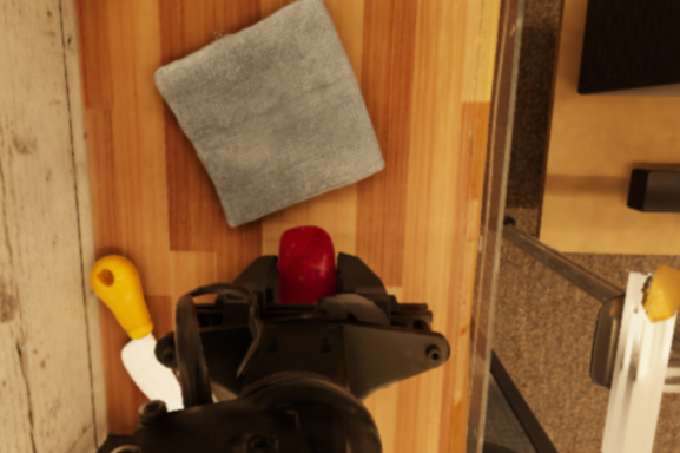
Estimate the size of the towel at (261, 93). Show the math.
Real span ≈ 10.1 cm
Endpoints: (235, 33), (308, 198)
Apparent span = √((308 − 235)² + (198 − 33)²) = 180 px
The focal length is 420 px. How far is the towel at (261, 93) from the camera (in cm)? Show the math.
Depth = focal length × real span ÷ apparent span = 420 × 10.1 ÷ 180 = 23.6 cm
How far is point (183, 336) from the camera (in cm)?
9.6
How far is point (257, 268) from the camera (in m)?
0.188
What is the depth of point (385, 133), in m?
0.250
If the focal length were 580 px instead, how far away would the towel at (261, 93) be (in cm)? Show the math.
Depth = focal length × real span ÷ apparent span = 580 × 10.1 ÷ 180 = 32.5 cm
